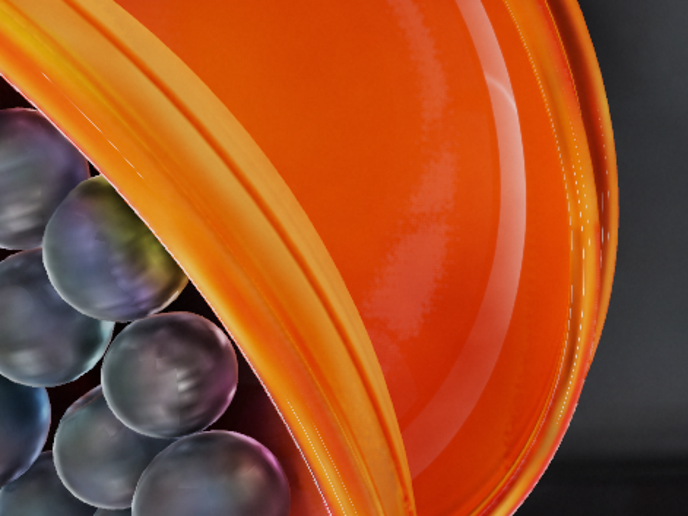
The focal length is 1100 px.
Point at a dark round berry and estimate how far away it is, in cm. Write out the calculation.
Location: (189, 370)
Edges: (101, 374), (238, 374)
Span in pixels = 238 - 101 = 137 px
Real span: about 1.6 cm
Distance = focal length * real span / span in pixels = 1100 * 1.6 / 137 = 12.8 cm
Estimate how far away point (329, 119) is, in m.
0.191
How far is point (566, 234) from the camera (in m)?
0.148
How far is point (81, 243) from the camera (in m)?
0.122
